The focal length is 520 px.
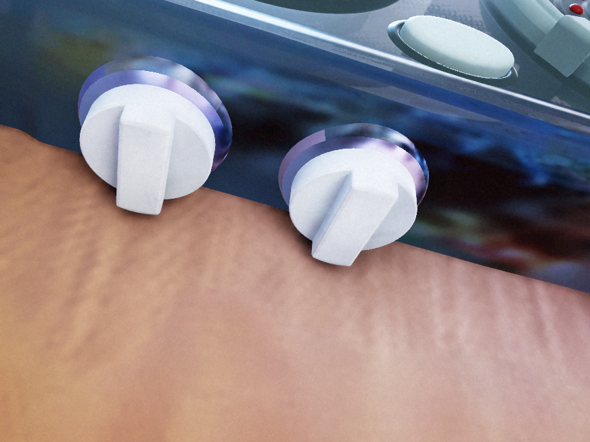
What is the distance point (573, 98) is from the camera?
0.450 feet

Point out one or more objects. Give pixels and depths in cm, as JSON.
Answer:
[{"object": "white stove button", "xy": [453, 51], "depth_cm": 12.4}, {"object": "stove knob", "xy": [153, 142], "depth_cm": 10.1}]

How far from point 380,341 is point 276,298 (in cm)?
2.6

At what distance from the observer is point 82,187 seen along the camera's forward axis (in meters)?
0.122

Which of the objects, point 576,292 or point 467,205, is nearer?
point 467,205

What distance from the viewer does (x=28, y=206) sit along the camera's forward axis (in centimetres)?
11.4

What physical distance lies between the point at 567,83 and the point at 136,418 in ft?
0.430

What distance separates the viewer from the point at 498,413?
0.123 metres

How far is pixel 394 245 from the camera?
144 millimetres

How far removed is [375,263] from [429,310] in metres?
0.018

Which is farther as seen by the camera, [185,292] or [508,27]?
[508,27]

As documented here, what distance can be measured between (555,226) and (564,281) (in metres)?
0.026

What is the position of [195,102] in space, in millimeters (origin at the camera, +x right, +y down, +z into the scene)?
(-21, -25, 108)

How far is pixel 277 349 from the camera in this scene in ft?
0.373

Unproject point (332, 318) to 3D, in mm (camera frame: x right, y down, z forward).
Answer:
(9, 23, 123)

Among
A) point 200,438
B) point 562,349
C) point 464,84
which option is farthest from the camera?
point 562,349

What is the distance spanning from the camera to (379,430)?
0.111 m

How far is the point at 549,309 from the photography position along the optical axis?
14.8 cm
